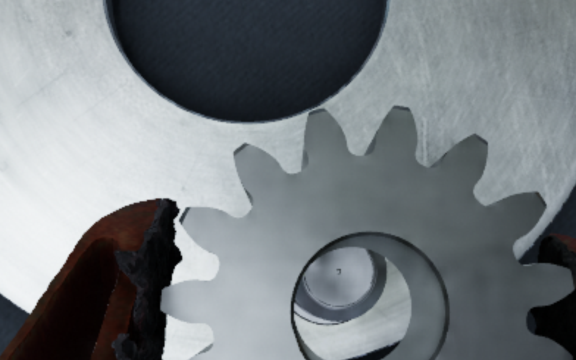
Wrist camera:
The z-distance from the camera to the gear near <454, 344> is 0.085 metres.
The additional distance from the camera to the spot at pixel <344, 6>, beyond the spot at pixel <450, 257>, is 0.076 metres.
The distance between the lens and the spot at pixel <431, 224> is 0.087 metres.
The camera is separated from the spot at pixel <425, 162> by 0.151 metres.
